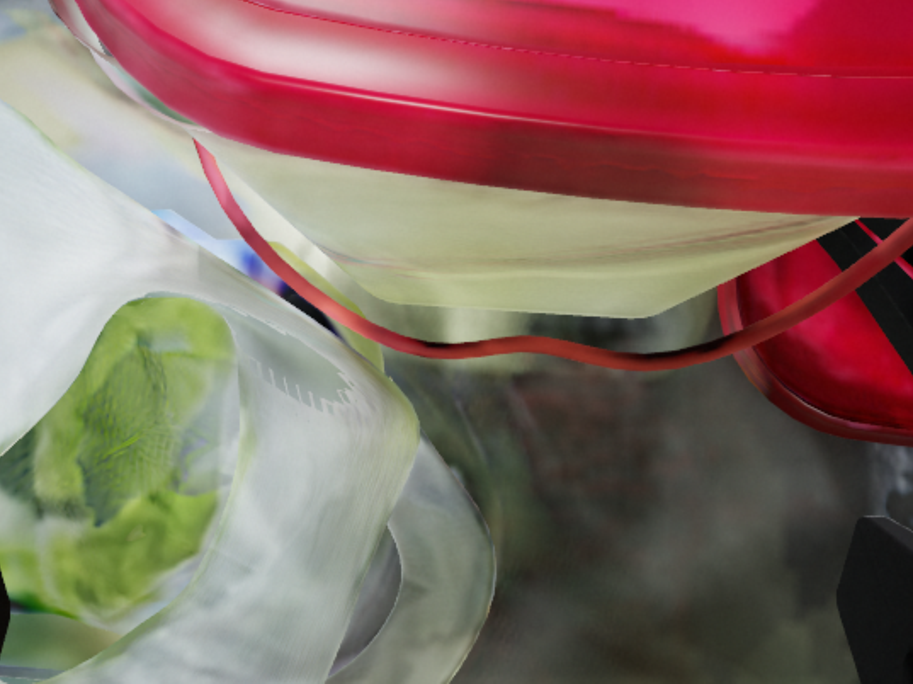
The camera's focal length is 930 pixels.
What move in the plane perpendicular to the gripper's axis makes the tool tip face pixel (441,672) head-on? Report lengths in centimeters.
Right by 0.8cm, down by 16.4cm.
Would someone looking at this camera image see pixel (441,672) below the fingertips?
Yes.
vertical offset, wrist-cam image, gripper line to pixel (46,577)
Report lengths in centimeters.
Down by 13.0cm.
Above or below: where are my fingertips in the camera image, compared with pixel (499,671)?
Above.
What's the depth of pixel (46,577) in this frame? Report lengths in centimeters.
28.0cm.
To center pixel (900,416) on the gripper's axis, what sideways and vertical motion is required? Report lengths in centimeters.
Right by 16.7cm, down by 11.1cm.
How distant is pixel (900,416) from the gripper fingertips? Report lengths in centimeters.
26.6cm.
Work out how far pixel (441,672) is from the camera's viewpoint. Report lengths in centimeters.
29.0cm.
